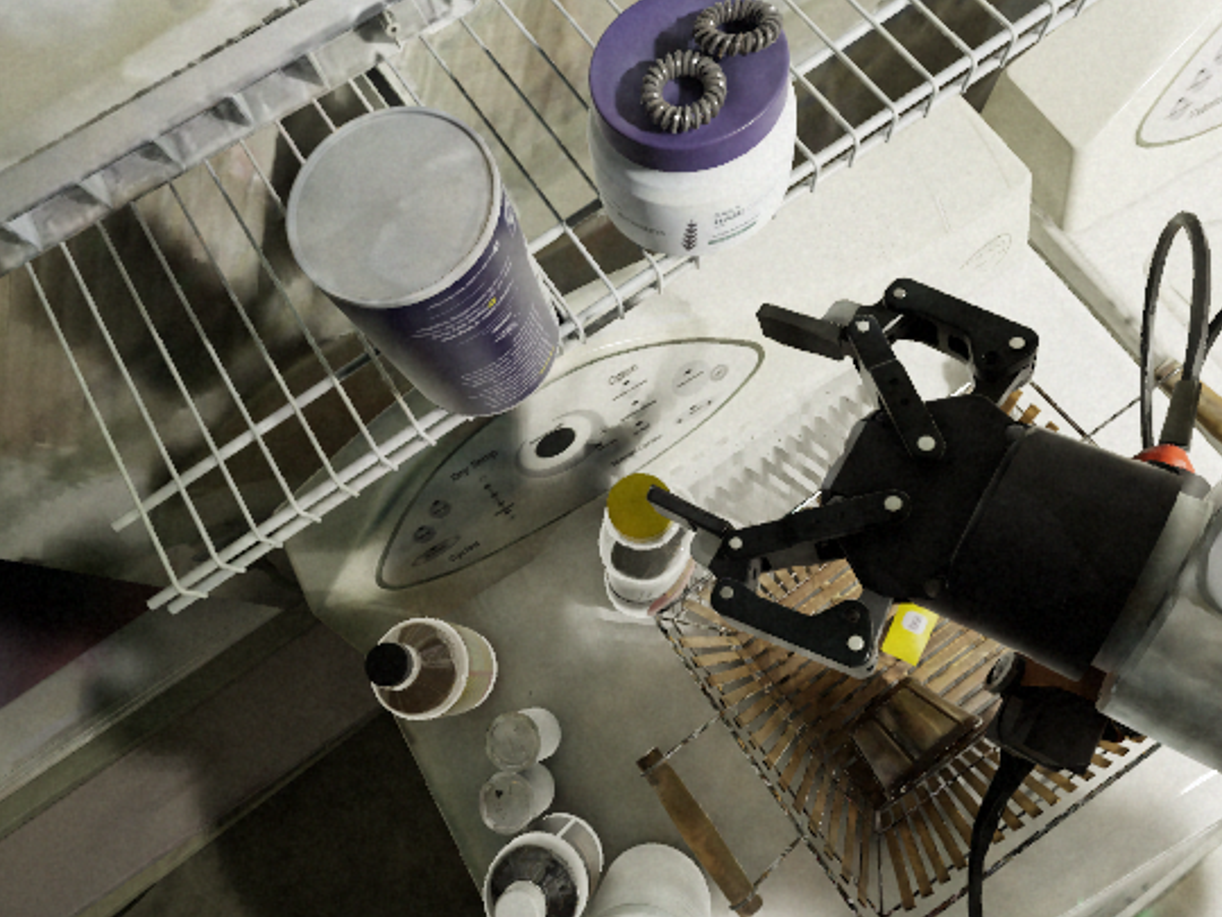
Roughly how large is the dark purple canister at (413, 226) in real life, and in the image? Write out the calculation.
Real size ~ 15.0 cm
Edge pixels: (328, 138), (551, 369)
Size in pixels = sqrt((551 - 328)**2 + (369 - 138)**2) = 321 px
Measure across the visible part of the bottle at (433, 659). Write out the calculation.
Real size ~ 6.8 cm
Edge pixels: (433, 618), (433, 717)
Size in pixels = 717 - 618 = 99 px
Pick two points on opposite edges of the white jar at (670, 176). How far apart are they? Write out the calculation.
Real size ~ 9.3 cm
Edge pixels: (597, 184), (791, 164)
Size in pixels = sqrt((791 - 597)**2 + (184 - 164)**2) = 195 px
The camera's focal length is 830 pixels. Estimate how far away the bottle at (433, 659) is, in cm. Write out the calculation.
Depth = focal length * real size / size in pixels = 830 * 6.8 / 99 = 57.0 cm
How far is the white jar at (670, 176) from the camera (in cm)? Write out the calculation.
Depth = focal length * real size / size in pixels = 830 * 9.3 / 195 = 39.6 cm
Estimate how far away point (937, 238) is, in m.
0.665
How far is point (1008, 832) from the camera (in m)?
0.613
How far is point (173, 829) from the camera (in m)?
1.494
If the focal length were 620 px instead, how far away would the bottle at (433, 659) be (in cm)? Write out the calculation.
Depth = focal length * real size / size in pixels = 620 * 6.8 / 99 = 42.6 cm
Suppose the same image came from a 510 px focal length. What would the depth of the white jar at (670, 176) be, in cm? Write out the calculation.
Depth = focal length * real size / size in pixels = 510 * 9.3 / 195 = 24.3 cm
